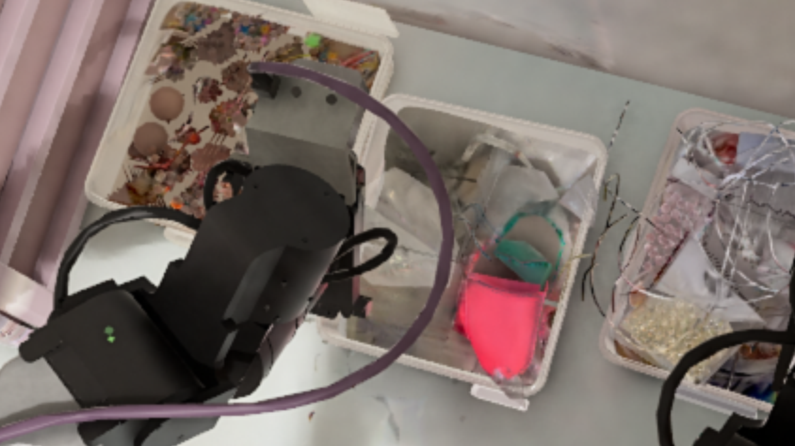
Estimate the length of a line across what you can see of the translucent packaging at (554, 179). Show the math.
Physical size ≈ 7.2 cm
Edges: (481, 169), (595, 185)
Size in pixels = √((595 − 481)² + (185 − 169)²) = 115 px
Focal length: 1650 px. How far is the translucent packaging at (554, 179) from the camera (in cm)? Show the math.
Distance = focal length × physical size / size in pixels = 1650 × 7.2 / 115 = 103.3 cm
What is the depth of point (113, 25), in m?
1.141
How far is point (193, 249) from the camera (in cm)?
80.6
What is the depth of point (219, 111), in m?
1.110
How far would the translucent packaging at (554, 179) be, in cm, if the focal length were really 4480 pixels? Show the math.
Distance = focal length × physical size / size in pixels = 4480 × 7.2 / 115 = 280.5 cm
